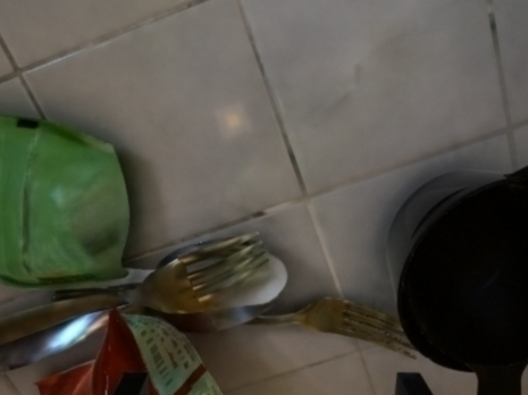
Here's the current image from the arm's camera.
### How far must the fingertips go to be at the metal utensil @ [64, 332]? In cm, please.
About 14.4 cm from the metal utensil @ [64, 332].

### tool tip to the metal fork @ [328, 313], distance please
In cm, please.
Roughly 10.3 cm.

### Looking down the gripper's axis, how far ahead of the tips is the green sachet @ [6, 198]? In cm, please.
5.4 cm forward.

### whats the distance gripper tips -> the surface at [512, 317]
In cm, please.
Approximately 13.9 cm.

